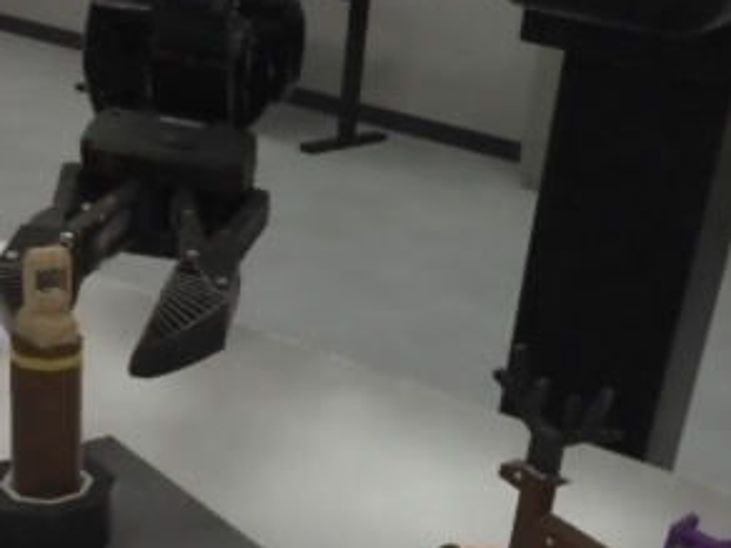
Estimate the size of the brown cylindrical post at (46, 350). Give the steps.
Physical span: about 9.1 cm
Edge pixels: (46, 248), (46, 499)
Span in the image = 499 - 248 = 251 px
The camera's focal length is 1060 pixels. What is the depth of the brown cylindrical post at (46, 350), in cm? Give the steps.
Depth = focal length * physical span / span in the image = 1060 * 9.1 / 251 = 38.4 cm
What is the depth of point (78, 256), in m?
0.46
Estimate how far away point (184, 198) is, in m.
0.50
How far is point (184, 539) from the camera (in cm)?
41.5
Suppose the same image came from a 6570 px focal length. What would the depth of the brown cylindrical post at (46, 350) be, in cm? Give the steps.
Depth = focal length * physical span / span in the image = 6570 * 9.1 / 251 = 238.2 cm
